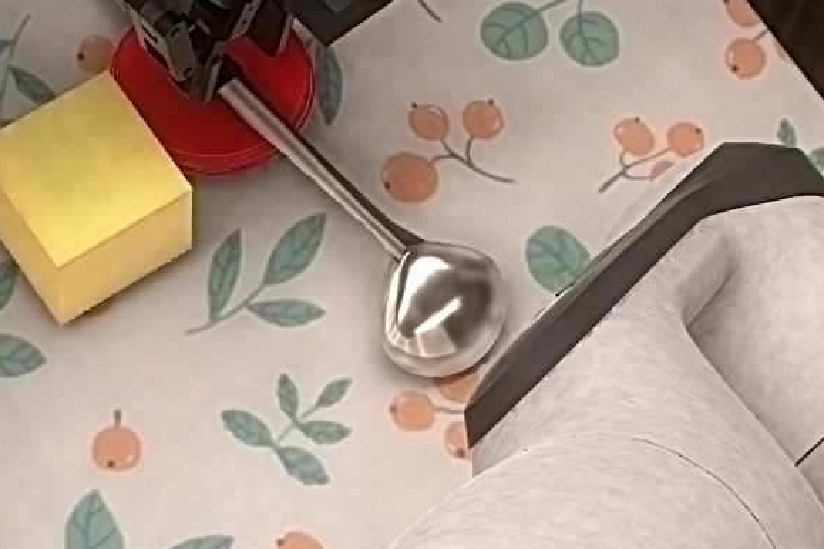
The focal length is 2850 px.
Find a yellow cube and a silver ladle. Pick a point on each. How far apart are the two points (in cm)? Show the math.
Yellow cube: at (64, 172), depth: about 126.9 cm
Silver ladle: at (430, 330), depth: about 130.4 cm
Offset across the image: about 17.5 cm
Depth offset = 130.4 - 126.9 = 3.5 cm
Distance = sqrt(offset across the image^2 + depth offset^2) = sqrt(17.5^2 + 3.5^2) = 17.8 cm
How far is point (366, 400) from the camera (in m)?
1.321
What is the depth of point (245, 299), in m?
1.332
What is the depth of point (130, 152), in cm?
127.8
